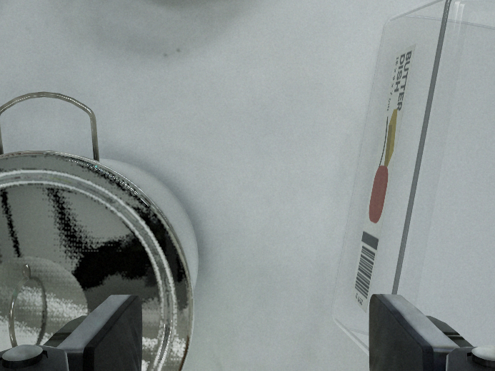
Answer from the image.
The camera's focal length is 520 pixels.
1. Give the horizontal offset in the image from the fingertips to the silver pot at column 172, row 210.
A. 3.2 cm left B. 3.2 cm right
A
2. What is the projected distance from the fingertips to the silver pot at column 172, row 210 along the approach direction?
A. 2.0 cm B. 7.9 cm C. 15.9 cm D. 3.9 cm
B
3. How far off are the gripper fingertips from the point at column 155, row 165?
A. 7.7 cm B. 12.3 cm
B
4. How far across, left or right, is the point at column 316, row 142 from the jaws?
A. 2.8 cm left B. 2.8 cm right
B
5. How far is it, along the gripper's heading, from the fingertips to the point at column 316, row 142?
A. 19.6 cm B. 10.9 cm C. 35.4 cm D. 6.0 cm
B
